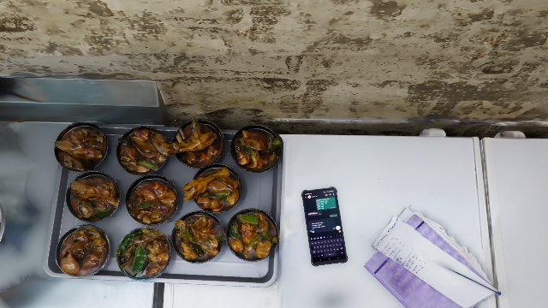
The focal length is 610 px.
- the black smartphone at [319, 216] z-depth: 1.28 m
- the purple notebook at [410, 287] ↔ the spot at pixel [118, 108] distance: 0.70 m
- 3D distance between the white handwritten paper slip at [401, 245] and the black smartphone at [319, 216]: 0.18 m
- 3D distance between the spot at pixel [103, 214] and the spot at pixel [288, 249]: 0.39 m
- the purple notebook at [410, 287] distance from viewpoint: 1.23 m
